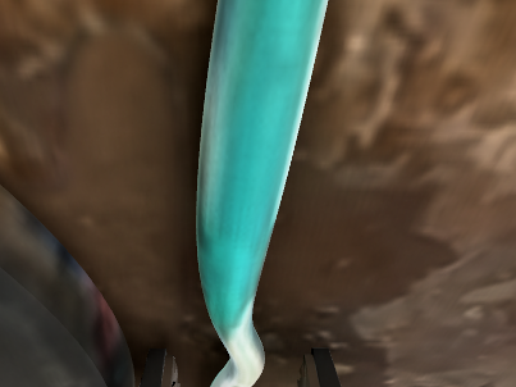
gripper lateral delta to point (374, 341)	right 0.035 m
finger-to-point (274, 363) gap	0.013 m
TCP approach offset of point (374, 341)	0.006 m
